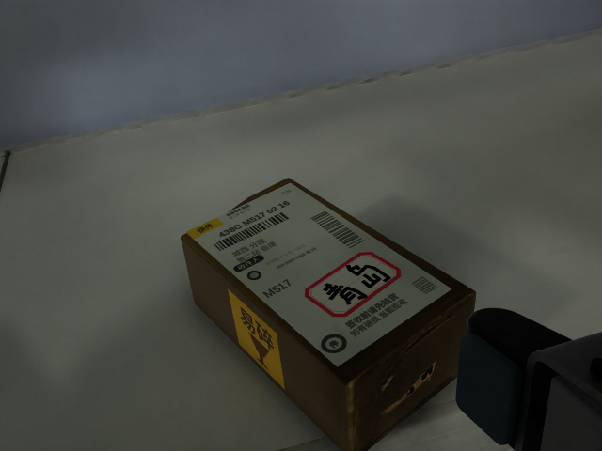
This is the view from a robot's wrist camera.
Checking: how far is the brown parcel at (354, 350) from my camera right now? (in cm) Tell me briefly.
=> About 26.2 cm from the camera.
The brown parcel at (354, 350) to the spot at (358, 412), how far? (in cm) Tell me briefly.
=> Somewhere around 2.7 cm.
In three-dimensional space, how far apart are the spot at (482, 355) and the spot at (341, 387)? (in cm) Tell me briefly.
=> roughly 12.0 cm
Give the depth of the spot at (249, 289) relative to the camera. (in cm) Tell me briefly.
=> I'd estimate 29.8 cm.
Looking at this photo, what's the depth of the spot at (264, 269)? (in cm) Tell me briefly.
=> Estimated at 31.0 cm.
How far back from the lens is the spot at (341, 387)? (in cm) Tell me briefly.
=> That's 25.3 cm.
